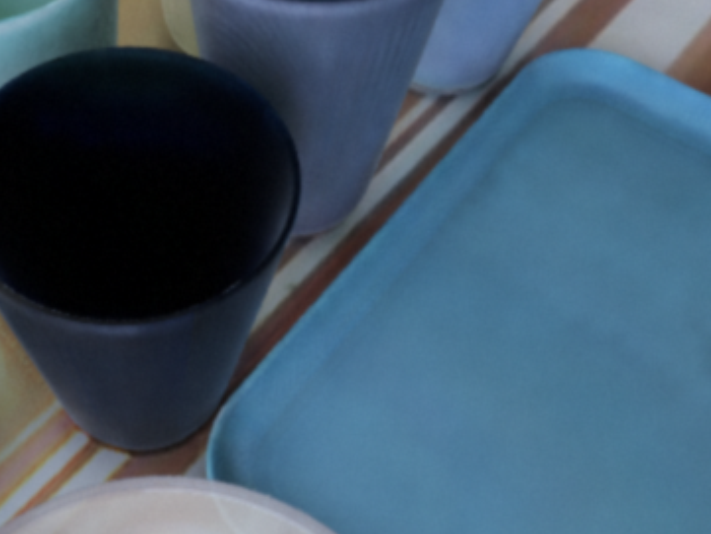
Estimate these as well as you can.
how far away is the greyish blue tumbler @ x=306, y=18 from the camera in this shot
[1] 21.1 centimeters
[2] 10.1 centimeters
1
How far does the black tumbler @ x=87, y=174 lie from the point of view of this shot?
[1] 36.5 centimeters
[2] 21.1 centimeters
2
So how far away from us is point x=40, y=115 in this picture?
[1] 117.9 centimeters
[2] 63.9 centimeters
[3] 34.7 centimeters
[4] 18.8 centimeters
4
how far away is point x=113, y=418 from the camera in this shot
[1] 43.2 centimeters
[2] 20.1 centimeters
2
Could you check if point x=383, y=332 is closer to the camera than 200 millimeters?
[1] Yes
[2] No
2
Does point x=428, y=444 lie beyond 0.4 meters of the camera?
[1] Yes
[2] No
2
